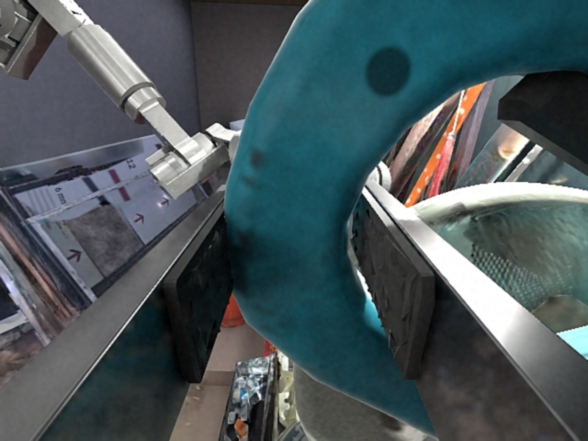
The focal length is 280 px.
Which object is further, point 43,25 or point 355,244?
point 43,25

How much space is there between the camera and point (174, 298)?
42 mm

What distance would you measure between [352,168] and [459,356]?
0.039 meters

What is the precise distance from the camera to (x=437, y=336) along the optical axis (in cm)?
4.1

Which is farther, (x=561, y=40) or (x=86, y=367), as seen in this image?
(x=561, y=40)

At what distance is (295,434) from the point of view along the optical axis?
38.5 centimetres

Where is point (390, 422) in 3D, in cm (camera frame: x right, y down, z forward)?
(6.7, 14.0, 19.5)

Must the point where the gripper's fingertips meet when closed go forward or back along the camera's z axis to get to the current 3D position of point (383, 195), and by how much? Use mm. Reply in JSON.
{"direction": "back", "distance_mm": 19}

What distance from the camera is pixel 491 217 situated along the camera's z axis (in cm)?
13.4

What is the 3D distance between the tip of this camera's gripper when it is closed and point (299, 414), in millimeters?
172

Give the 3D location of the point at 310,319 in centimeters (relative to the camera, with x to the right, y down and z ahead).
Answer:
(0.5, 2.7, 7.6)

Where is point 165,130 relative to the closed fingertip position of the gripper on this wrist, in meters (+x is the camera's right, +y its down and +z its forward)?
(-0.217, -0.150, 0.380)

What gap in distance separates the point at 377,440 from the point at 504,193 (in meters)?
0.190

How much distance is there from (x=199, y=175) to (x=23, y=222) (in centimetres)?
147.5

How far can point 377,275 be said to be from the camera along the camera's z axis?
0.208 feet

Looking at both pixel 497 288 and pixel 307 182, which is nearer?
pixel 497 288

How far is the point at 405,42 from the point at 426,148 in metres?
0.727

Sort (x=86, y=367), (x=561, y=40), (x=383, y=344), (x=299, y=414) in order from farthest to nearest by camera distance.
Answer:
(x=299, y=414)
(x=383, y=344)
(x=561, y=40)
(x=86, y=367)

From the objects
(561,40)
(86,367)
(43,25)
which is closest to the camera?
(86,367)

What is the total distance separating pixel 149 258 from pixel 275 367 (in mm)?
578

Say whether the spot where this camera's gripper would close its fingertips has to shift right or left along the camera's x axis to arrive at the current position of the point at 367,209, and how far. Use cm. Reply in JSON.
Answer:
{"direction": "right", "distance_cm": 1.7}

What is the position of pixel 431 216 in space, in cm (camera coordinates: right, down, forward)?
(6.9, -0.2, 14.1)

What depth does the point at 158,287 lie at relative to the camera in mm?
41

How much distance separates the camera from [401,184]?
76.1 centimetres

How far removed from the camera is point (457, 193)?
0.149 meters

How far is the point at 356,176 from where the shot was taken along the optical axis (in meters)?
0.062

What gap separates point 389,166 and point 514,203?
96.0 cm
